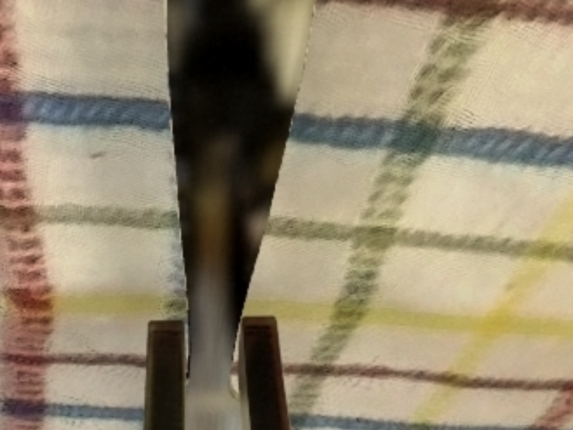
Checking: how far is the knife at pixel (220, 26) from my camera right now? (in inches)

2.8 inches

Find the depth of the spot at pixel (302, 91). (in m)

0.111 meters

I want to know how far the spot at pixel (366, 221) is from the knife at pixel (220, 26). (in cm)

7.7 centimeters

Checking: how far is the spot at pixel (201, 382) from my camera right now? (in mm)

130 millimeters

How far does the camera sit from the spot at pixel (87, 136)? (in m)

0.109 meters

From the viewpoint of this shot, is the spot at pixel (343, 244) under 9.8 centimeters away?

no

